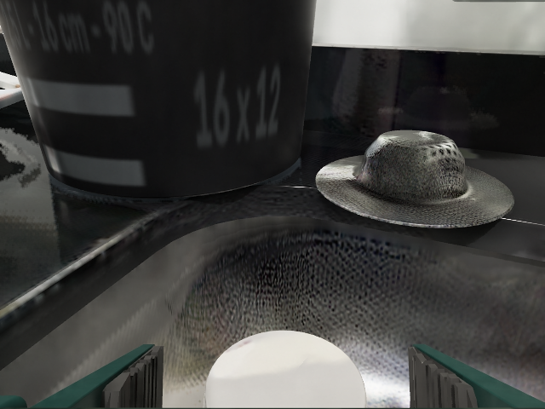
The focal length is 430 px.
depth at the sink strainer near <374, 184>: 20.0 cm.
the spot at <230, 137> distance from viewpoint: 19.1 cm.
closer to camera (the spot at <206, 86> vs the spot at <541, 394>): The spot at <206, 86>.
farther from viewpoint the spot at <206, 248> vs the spot at <65, 42>: The spot at <206, 248>.
depth at the spot at <62, 110>: 18.2 cm.
